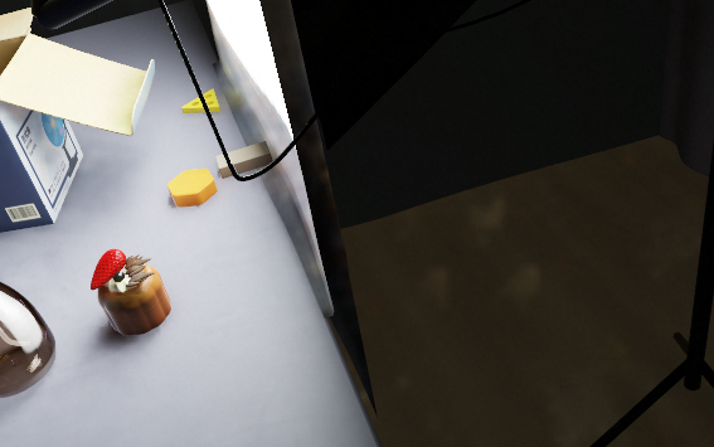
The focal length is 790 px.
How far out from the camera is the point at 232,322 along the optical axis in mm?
684

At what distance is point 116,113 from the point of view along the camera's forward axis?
81.4 cm

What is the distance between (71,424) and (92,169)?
39.0cm

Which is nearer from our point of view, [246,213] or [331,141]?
[331,141]

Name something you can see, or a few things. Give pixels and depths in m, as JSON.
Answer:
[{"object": "brown chocolate cake", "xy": [130, 307], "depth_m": 0.671}, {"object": "orange block", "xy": [200, 190], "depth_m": 0.827}]

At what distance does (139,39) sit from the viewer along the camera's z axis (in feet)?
3.989

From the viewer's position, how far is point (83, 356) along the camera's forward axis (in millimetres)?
684

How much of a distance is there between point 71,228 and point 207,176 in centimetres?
15.5

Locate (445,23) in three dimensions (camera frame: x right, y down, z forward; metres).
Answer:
(0.071, -0.161, 0.637)

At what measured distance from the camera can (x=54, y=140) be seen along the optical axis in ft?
2.917

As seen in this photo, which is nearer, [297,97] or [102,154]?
[297,97]

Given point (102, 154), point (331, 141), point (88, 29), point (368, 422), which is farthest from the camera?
point (88, 29)

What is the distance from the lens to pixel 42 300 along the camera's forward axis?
756 millimetres

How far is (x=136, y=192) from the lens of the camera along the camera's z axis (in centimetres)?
87.7

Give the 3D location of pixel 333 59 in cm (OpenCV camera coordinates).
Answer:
(-2.1, -14.7, 71.1)

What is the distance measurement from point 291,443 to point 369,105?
0.875 ft

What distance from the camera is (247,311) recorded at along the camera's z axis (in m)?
0.692

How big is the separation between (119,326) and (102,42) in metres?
0.687
